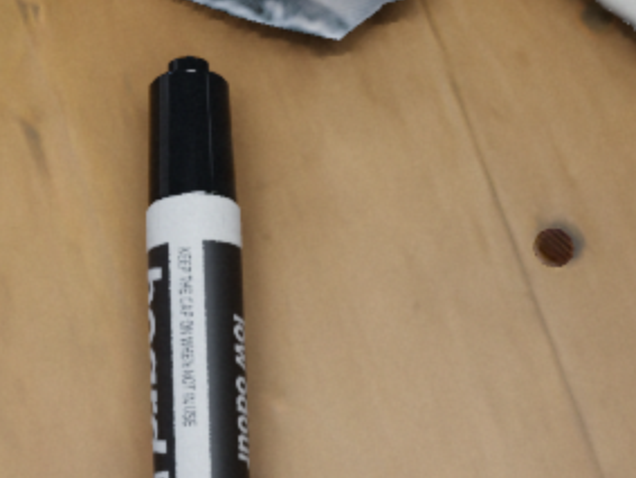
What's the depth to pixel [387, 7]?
Maybe 27.6 cm.
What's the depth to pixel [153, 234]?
Maybe 24.3 cm.
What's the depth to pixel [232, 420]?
Maybe 23.3 cm.
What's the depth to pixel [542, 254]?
Maybe 26.4 cm.
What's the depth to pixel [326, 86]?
Maybe 27.0 cm.
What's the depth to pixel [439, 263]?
Maybe 26.2 cm.
